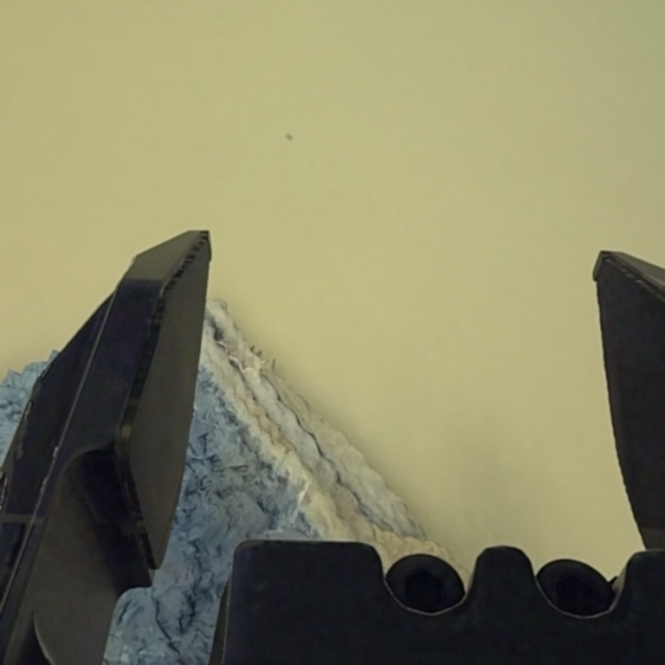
1. For this image, determine the depth of point (45, 639). Measure in centimetres.
Looks like 6.9 centimetres.
2. For this image, determine the depth of point (456, 59). Measure in centimetres.
Looks like 31.3 centimetres.
3. For this image, determine the depth of point (106, 227). Measure in centimetres.
Looks like 21.9 centimetres.
4. For this image, determine the depth of point (262, 509). Measure in centimetres.
Looks like 17.3 centimetres.
5. For this image, determine the depth of point (442, 483). Measure in centimetres.
Looks like 22.4 centimetres.
6. For this image, determine the depth of point (233, 104). Measure in centimetres.
Looks like 25.7 centimetres.
7. For this image, determine the depth of point (52, 14). Measure in centimetres.
Maybe 24.5 centimetres.
